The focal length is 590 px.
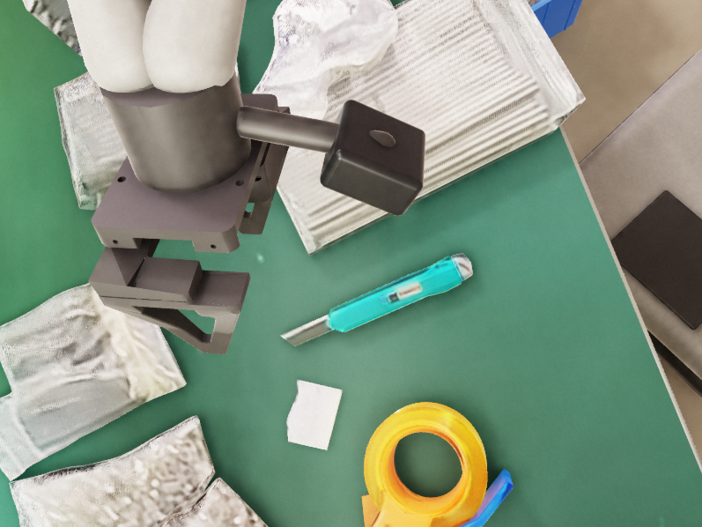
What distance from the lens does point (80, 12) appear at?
0.22 metres

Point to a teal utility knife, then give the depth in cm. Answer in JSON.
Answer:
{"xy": [366, 310], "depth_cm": 57.2}

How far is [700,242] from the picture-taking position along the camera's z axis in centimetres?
103.8

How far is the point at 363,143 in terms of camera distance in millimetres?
251

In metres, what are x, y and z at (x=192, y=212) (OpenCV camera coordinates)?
(-0.068, -0.022, 0.250)

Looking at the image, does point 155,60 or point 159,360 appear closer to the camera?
point 155,60

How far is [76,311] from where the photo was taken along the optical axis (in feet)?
2.06

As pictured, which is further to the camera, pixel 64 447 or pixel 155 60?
pixel 64 447

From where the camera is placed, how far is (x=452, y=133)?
1.859ft

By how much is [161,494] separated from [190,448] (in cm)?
5.0

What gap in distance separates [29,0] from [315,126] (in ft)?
1.57

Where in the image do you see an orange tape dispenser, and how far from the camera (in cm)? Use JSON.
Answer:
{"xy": [447, 523], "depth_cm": 50.5}

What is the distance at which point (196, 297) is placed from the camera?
0.839 ft

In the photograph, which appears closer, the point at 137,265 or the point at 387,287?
the point at 137,265

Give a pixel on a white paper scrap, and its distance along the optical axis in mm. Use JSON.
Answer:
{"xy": [323, 404], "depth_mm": 580}

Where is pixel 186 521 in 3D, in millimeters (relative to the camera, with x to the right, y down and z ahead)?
(-153, 239, 541)

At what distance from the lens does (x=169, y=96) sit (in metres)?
0.23

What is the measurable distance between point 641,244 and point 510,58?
625 mm

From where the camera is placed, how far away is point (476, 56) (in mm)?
572

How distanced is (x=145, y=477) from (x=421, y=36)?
1.679 feet

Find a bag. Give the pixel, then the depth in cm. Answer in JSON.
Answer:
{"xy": [328, 32], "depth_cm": 54.6}
